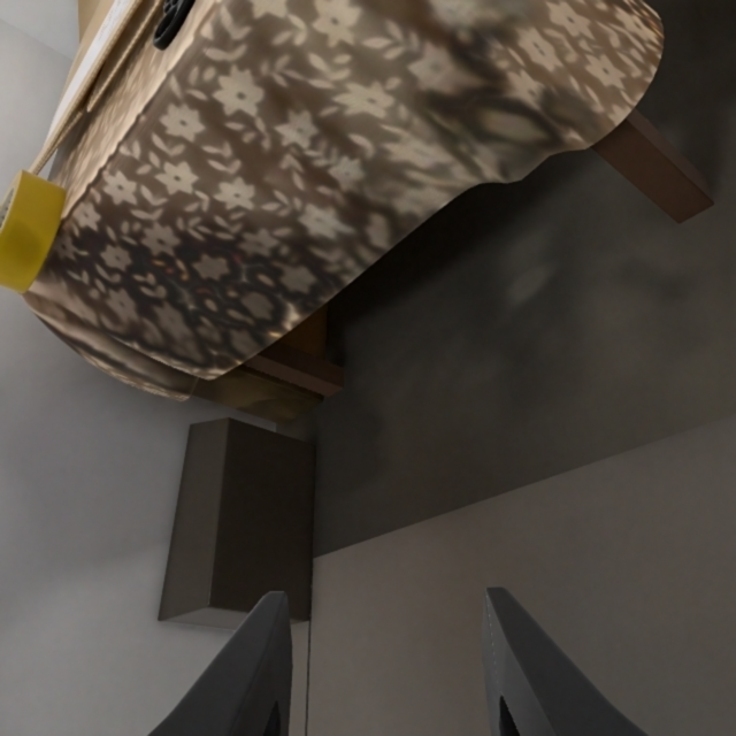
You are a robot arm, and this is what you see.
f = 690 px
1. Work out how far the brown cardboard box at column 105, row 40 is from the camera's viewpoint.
73.7 cm
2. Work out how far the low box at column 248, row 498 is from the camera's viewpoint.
90.8 cm
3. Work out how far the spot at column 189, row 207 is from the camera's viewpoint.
62.4 cm
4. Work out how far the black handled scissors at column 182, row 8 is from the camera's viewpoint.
51.3 cm
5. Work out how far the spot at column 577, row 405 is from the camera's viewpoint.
68.4 cm
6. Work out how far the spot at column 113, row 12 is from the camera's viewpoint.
75.6 cm
